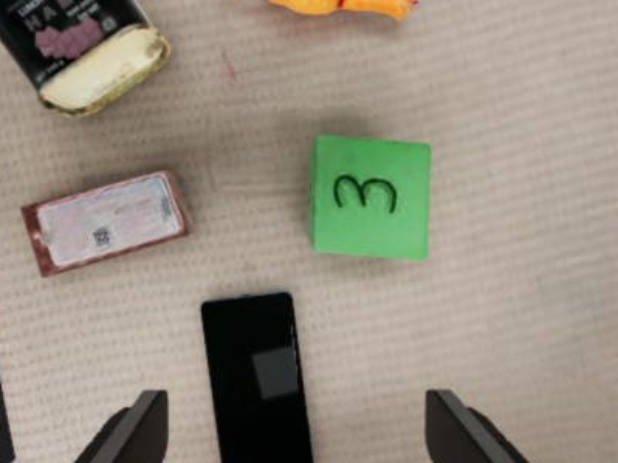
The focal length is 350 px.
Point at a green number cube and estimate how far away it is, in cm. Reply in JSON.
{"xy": [343, 211], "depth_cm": 21.1}
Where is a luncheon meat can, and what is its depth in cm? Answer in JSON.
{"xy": [51, 6], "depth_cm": 22.1}
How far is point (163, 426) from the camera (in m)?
0.110
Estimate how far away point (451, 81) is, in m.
0.278
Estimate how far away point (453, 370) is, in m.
0.284
